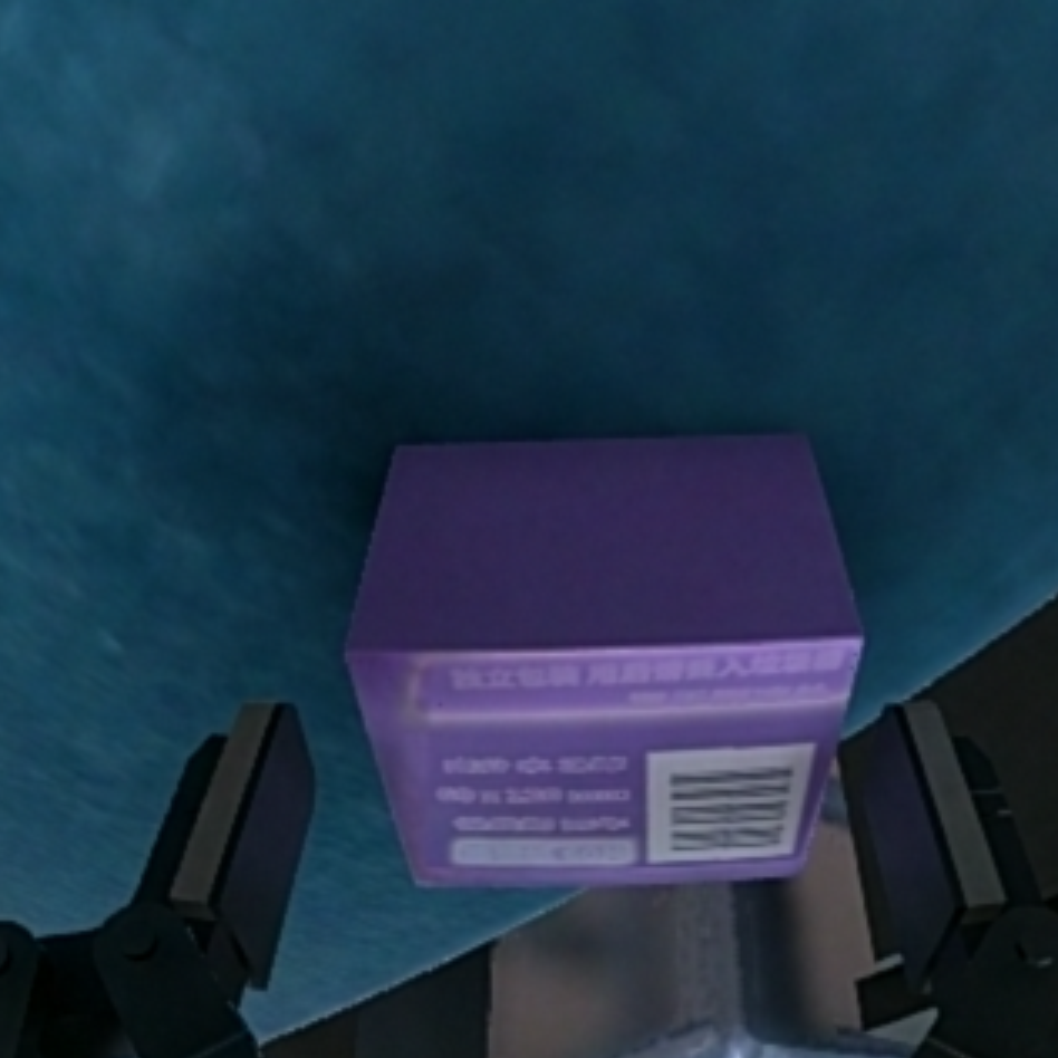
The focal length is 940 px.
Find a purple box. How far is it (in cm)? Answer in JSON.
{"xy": [621, 654], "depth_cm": 11.5}
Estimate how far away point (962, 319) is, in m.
0.136
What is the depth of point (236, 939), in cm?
9.8
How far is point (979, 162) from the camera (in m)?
0.120
